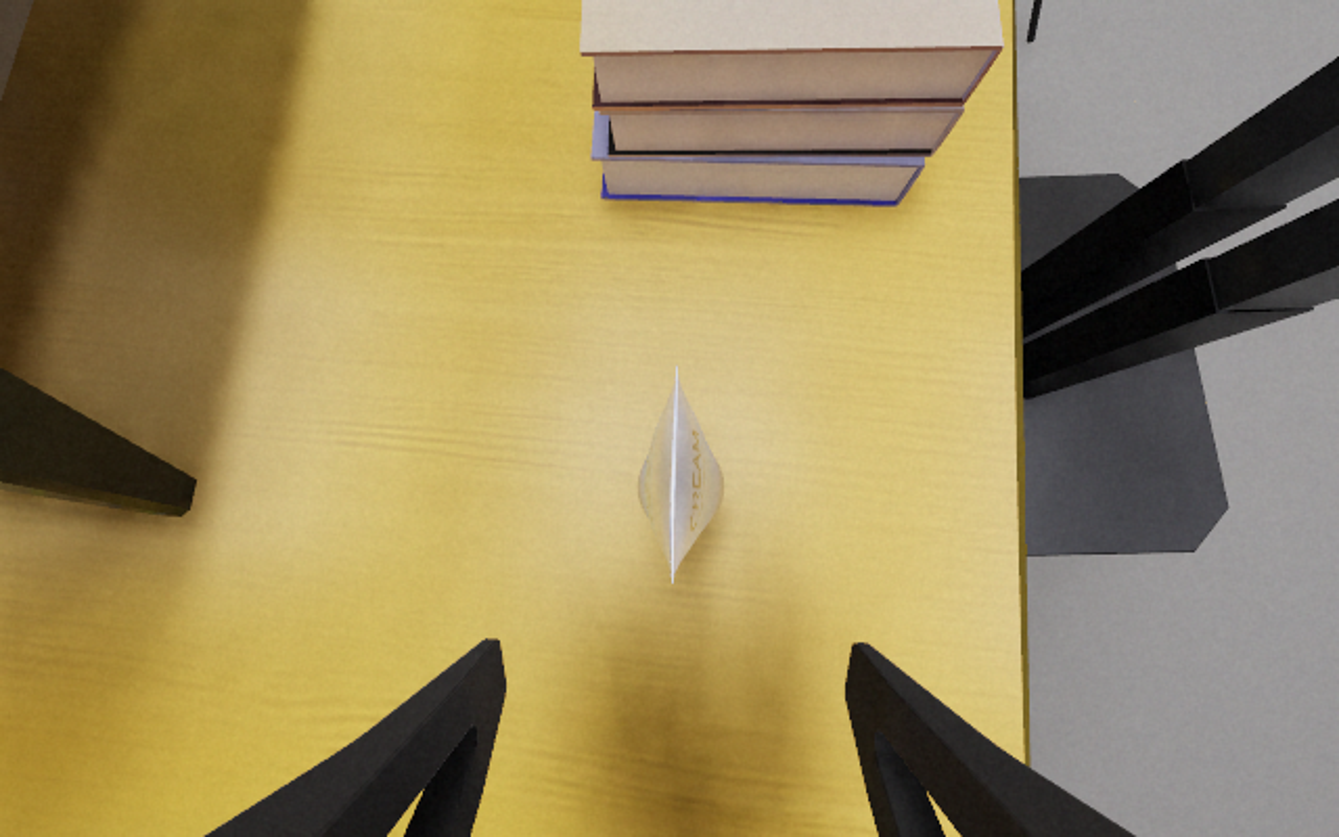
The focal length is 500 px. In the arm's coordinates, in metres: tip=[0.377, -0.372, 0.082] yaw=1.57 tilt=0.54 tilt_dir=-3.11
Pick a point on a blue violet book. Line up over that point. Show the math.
Blue violet book: at (651, 181)
Spot straight below the gripper: (679, 571)
Gap right in the image: about -0.017 m
Gap up in the image: about 0.204 m
Image right, in the arm's axes = (cos(yaw), sin(yaw)) = (cos(1.57), sin(1.57)) = (0.001, 1.000)
Image up, in the arm's axes = (-sin(yaw), cos(yaw)) = (-1.000, 0.001)
Move = gap right * image right + gap up * image up = -0.017 * (0.001, 1.000) + 0.204 * (-1.000, 0.001) = (-0.204, -0.017) m
Target = tip + move = (0.377, -0.372) + (-0.204, -0.017) = (0.173, -0.389) m
Distance to move = sqrt((-0.204)^2 + (-0.017)^2) = 0.205 m
Already lined up (within 0.02 m)? 0.205 >= 0.02, so no
